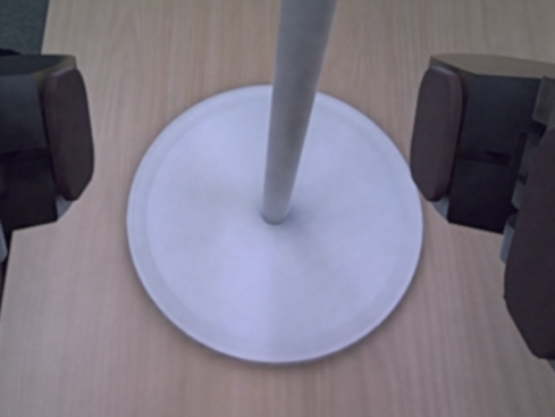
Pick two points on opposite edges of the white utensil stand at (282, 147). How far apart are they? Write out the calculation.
Physical size ≈ 18.6 cm
Endpoints: (131, 184), (376, 125)
Size in pixels = √((376 − 131)² + (184 − 125)²) = 252 px
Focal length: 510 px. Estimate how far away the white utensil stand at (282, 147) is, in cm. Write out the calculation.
Distance from the camera = focal length × physical size ÷ size in pixels = 510 × 18.6 ÷ 252 = 37.6 cm
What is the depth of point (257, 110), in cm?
38.6
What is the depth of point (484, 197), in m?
0.111
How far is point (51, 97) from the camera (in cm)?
11.1
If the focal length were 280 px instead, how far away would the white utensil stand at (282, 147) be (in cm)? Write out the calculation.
Distance from the camera = focal length × physical size ÷ size in pixels = 280 × 18.6 ÷ 252 = 20.7 cm
